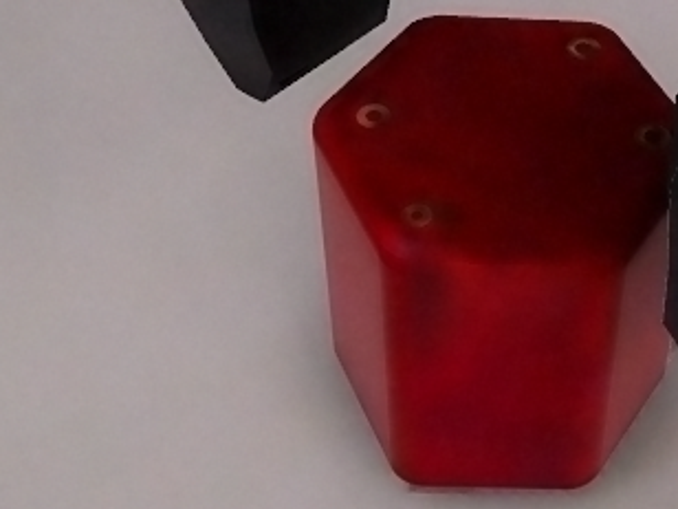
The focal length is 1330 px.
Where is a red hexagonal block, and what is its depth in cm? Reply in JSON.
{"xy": [525, 349], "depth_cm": 13.8}
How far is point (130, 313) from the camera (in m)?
0.174
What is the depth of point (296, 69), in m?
0.152
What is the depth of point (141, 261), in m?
0.181
